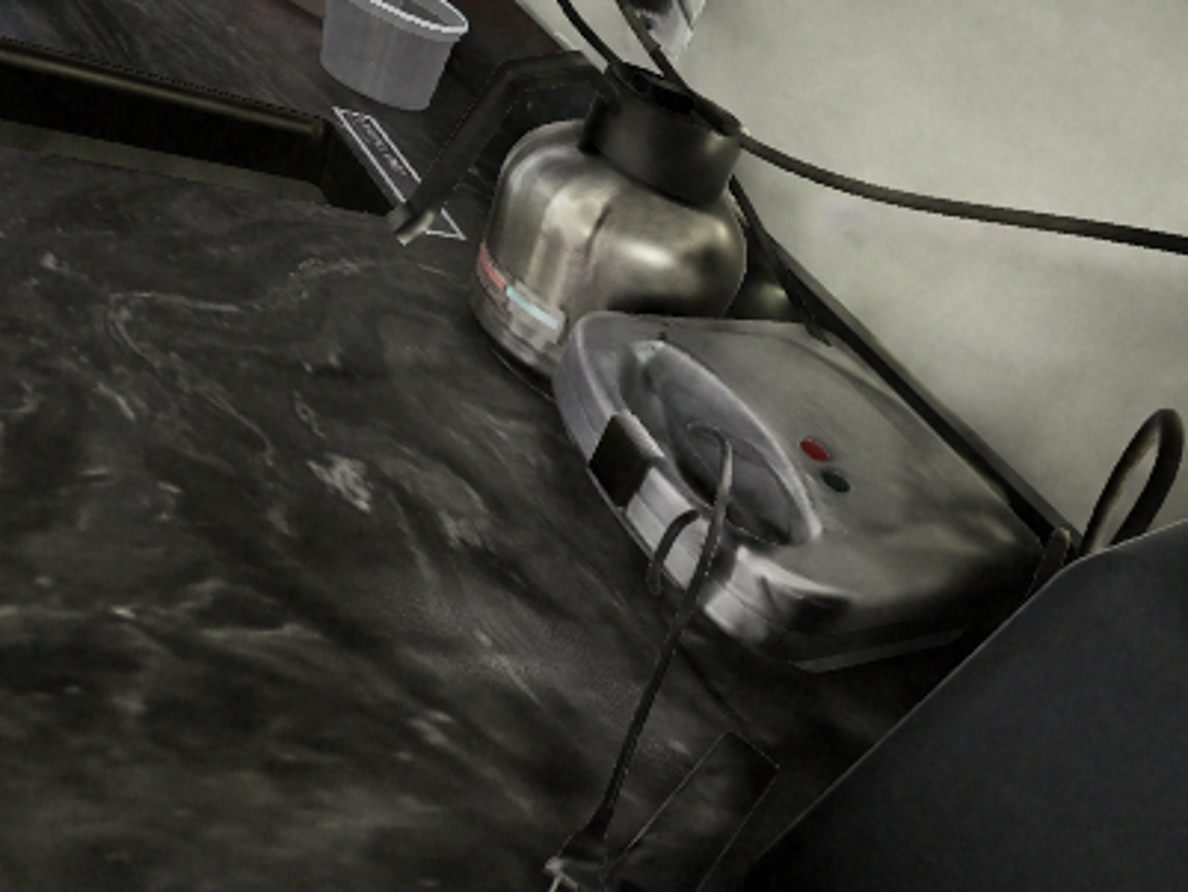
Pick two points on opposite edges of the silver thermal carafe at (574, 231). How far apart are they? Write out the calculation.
Real span ~ 16.9 cm
Opposite edges: (486, 337), (672, 115)
Span in the image = sqrt((672 - 486)**2 + (337 - 115)**2) = 290 px
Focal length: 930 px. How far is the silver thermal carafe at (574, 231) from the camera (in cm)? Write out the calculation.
Depth = focal length * real span / span in the image = 930 * 16.9 / 290 = 54.2 cm
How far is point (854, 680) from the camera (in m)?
0.50
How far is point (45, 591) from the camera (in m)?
0.32
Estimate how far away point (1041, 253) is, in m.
0.54
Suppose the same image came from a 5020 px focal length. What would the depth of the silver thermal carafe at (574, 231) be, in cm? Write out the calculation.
Depth = focal length * real span / span in the image = 5020 * 16.9 / 290 = 292.5 cm
